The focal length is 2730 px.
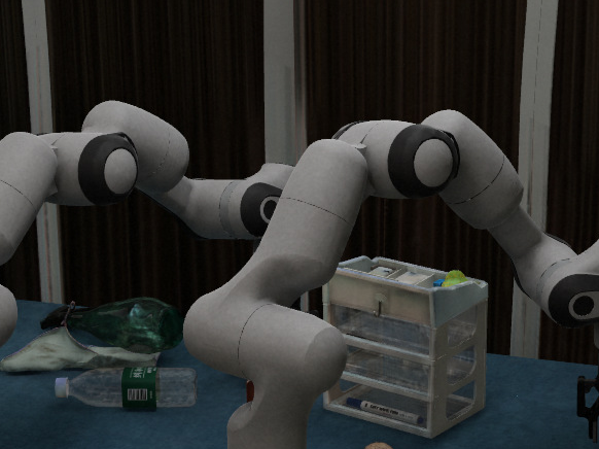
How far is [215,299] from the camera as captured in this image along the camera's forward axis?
377.8 centimetres

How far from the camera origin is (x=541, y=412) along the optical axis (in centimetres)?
437.9

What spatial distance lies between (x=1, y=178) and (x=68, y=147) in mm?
138

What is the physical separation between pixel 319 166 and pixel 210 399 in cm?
80.2

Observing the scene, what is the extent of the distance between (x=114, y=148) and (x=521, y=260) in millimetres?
634

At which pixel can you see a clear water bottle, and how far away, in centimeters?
[142,381], 440.5 centimeters

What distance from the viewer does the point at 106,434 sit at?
4.336 metres

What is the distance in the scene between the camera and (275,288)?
3.775 meters

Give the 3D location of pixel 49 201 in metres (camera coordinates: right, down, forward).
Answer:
(-0.375, -0.035, 4.124)

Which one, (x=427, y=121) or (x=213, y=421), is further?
(x=213, y=421)

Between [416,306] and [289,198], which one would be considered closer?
[289,198]

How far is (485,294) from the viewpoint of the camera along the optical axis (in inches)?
170.43

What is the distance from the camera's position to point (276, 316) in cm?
371.8

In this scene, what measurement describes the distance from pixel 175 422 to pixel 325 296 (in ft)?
1.035

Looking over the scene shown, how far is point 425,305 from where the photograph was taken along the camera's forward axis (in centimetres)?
423.5

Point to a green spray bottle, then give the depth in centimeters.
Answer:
[149, 326], 456.7 centimeters

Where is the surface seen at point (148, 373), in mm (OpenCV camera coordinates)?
(-243, 240, 4416)

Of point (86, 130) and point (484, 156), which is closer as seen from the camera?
point (484, 156)

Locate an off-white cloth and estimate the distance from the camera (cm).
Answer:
(49, 354), 459.1 cm

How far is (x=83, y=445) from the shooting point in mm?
4296
